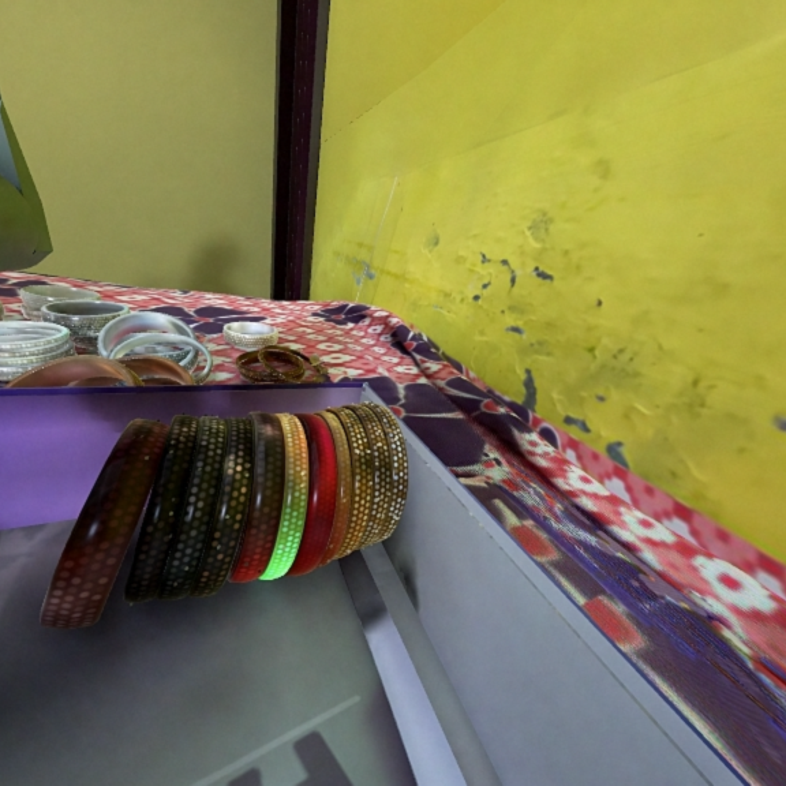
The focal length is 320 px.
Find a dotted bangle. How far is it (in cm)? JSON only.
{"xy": [283, 556], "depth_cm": 10.9}
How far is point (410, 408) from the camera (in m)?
0.31
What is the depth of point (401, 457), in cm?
13.1
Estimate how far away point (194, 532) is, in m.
0.10
